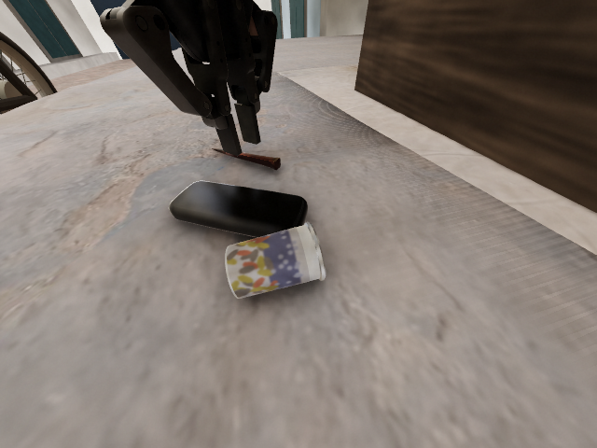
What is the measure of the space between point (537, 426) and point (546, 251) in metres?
0.111

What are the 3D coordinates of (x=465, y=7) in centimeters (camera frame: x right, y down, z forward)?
(18.6, -23.9, 20.2)

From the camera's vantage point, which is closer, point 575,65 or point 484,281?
point 484,281

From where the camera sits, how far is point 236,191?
0.158m

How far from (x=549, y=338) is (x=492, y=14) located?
290 mm

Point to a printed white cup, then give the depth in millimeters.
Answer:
(278, 254), 93 millimeters

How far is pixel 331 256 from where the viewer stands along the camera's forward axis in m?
0.129

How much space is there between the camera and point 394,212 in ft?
0.513

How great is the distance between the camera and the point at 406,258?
0.413 ft

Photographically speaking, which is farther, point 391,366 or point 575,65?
point 575,65

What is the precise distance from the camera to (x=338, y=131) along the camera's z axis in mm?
278

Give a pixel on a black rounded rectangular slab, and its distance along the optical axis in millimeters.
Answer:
(266, 212), 140 millimeters

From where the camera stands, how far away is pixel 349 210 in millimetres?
160

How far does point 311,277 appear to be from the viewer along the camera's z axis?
3.88 inches

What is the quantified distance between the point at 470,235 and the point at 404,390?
0.119 meters

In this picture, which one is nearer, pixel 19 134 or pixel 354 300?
pixel 354 300

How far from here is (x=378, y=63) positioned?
347 millimetres

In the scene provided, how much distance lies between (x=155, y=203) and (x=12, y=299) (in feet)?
0.321

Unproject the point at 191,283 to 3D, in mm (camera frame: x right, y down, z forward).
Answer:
(-69, 38, 118)
